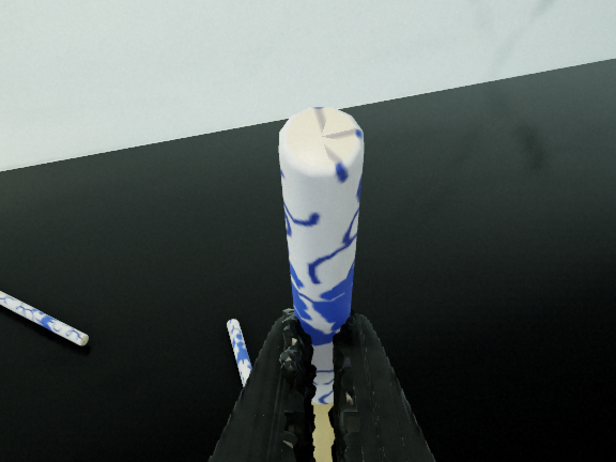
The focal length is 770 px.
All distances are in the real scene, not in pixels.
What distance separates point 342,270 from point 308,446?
0.102 feet

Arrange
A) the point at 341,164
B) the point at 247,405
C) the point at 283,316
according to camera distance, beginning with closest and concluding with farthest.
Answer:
the point at 341,164
the point at 247,405
the point at 283,316

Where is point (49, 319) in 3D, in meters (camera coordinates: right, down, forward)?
(-0.153, 0.052, 0.459)

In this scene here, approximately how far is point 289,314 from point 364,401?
2.1cm

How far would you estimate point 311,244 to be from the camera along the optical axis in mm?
73

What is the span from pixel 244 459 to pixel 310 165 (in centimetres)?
3.1

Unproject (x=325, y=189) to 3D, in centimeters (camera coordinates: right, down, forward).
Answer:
(0.1, -0.3, 6.3)

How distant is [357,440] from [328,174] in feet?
0.100

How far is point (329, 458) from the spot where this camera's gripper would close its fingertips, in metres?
0.076

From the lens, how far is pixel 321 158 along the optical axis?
6.2cm

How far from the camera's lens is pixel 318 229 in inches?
2.76

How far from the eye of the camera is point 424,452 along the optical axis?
7.6cm

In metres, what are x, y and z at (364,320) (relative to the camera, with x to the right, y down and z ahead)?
(0.007, 0.012, 0.102)

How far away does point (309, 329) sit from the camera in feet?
0.314

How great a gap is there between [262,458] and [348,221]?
0.082 ft

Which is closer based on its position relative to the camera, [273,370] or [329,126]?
[329,126]

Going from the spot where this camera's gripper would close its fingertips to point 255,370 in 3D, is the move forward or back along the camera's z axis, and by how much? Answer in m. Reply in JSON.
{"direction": "back", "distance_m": 0.019}

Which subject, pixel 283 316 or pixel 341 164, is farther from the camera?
pixel 283 316

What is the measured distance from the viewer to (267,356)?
0.093 metres

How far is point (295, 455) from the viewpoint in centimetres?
7.9

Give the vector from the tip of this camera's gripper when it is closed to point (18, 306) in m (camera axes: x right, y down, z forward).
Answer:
(-0.177, 0.030, 0.362)

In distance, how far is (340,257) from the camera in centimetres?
7.7

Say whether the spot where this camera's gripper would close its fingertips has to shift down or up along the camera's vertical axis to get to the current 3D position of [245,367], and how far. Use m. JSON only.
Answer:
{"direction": "down", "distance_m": 0.059}

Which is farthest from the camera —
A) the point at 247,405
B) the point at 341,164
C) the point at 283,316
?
the point at 283,316

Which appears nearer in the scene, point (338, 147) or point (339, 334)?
point (338, 147)

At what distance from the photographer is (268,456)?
0.248ft
